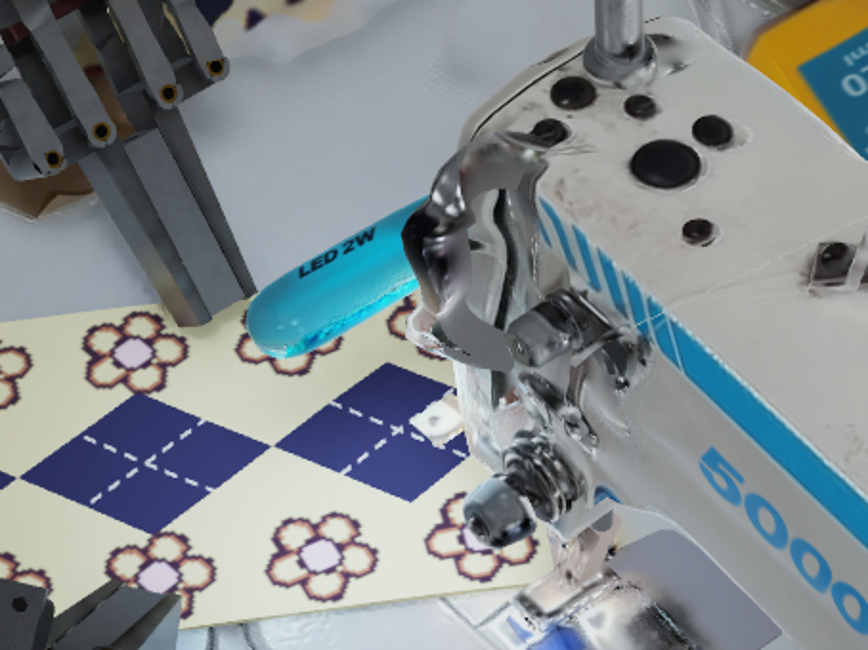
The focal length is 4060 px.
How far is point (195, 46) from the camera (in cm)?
128.4
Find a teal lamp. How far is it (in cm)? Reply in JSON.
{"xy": [291, 299], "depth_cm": 113.4}
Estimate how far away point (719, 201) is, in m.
1.053
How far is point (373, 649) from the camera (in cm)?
122.2
